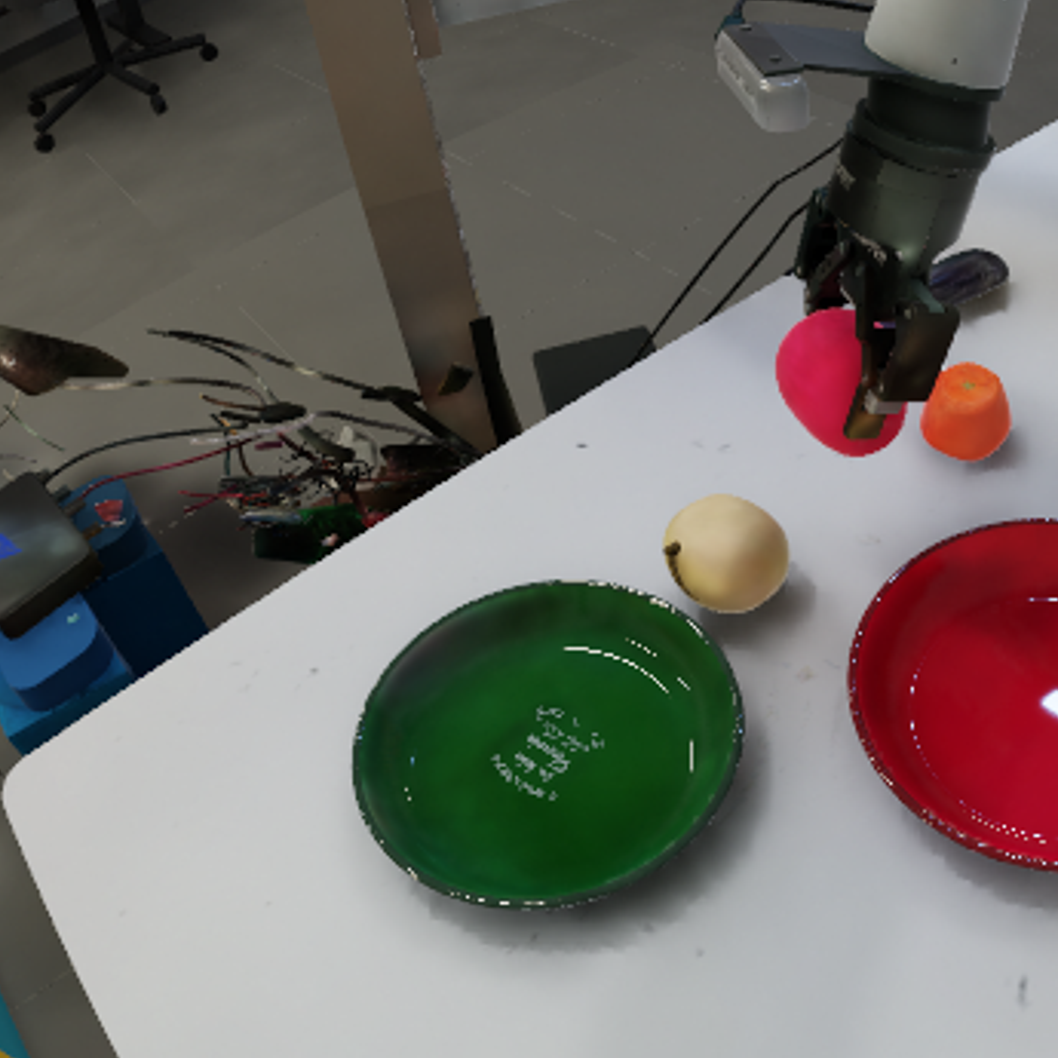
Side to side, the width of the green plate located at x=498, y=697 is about 0.226 m.
